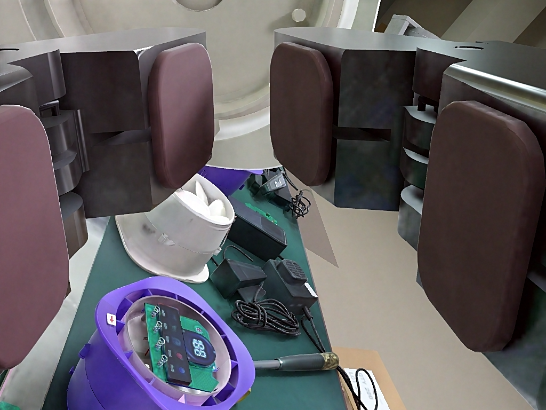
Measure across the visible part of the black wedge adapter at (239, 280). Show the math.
Physical span: about 7.8 cm
Edges: (221, 262), (259, 300)
Span in the image = sqrt((259 - 221)^2 + (300 - 262)^2) = 54 px
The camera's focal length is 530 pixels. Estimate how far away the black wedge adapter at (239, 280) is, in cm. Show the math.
Distance = focal length * physical span / span in the image = 530 * 7.8 / 54 = 76.6 cm
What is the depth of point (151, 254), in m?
0.685
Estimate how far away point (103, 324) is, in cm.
41.4
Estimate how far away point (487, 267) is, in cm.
6.2
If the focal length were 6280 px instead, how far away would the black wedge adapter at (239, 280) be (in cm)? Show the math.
Distance = focal length * physical span / span in the image = 6280 * 7.8 / 54 = 907.1 cm
